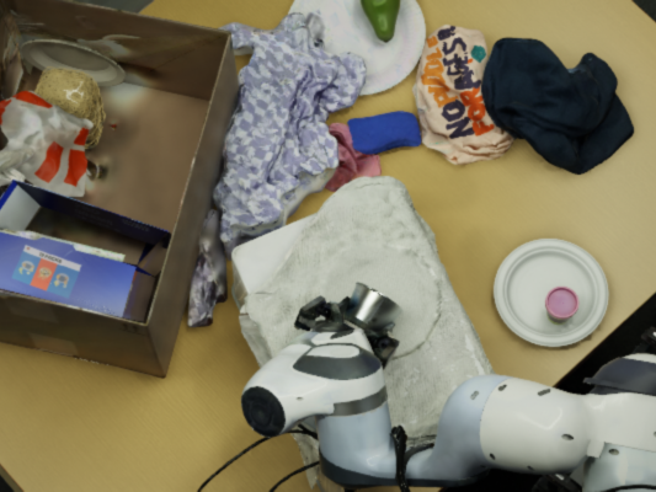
* **the peach printed cloth near (448,99) distance from lens (feet):** 9.6
* **camera depth of the purple patterned cloth near (259,193) (feet):** 9.2
* **the white plate near (516,274) z-depth (feet):** 9.3
* **the dark navy cloth near (518,70) distance from viewpoint (feet):** 9.5
* **pixel (608,38) depth (from camera) (feet):** 9.8
